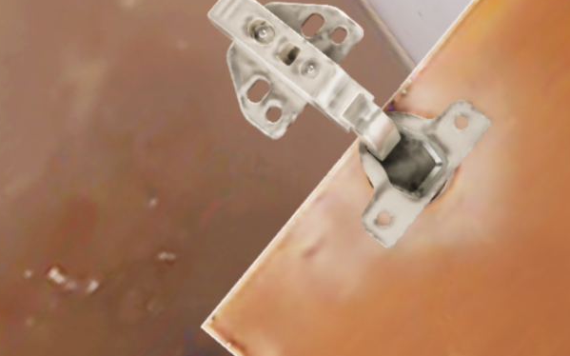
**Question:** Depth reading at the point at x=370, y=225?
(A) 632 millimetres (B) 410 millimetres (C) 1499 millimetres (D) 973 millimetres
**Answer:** B

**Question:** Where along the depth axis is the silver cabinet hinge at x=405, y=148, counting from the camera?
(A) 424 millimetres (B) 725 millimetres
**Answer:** A

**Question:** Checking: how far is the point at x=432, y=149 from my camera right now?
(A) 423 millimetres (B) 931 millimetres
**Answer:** A

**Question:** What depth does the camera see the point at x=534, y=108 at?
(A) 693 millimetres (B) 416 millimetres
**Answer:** B

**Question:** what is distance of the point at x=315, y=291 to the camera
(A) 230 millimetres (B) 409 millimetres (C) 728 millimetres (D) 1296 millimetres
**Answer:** B

